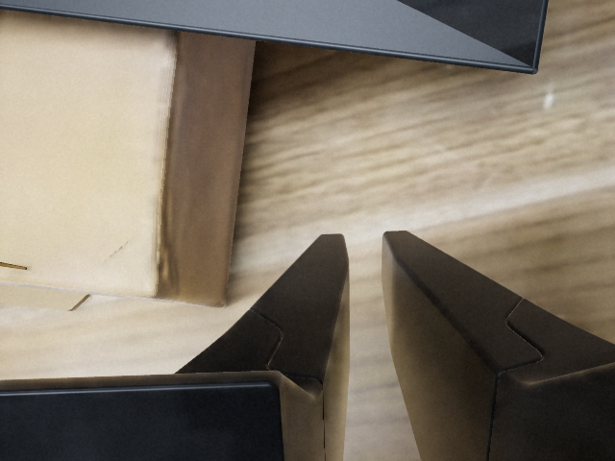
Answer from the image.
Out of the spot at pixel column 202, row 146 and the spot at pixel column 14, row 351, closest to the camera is the spot at pixel column 202, row 146.
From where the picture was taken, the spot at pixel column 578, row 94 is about 7.1 inches away.
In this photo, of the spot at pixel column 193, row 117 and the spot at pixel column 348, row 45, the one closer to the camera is the spot at pixel column 348, row 45.
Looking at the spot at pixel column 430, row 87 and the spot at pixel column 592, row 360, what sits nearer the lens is the spot at pixel column 592, row 360.
